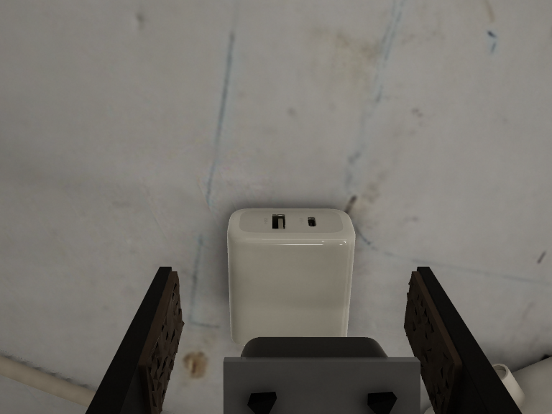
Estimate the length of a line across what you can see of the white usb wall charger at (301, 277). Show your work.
True size ~ 4.6 cm
Edges: (228, 277), (352, 277)
Size in pixels = 352 - 228 = 124 px
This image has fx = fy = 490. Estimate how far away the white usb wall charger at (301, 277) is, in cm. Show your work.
Depth = focal length * true size / size in pixels = 490 * 4.6 / 124 = 18.2 cm
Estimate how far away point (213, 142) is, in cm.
18.8
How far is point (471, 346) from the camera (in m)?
0.132
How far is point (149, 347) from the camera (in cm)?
13.3
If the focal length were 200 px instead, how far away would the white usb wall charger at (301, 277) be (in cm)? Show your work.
Depth = focal length * true size / size in pixels = 200 * 4.6 / 124 = 7.4 cm
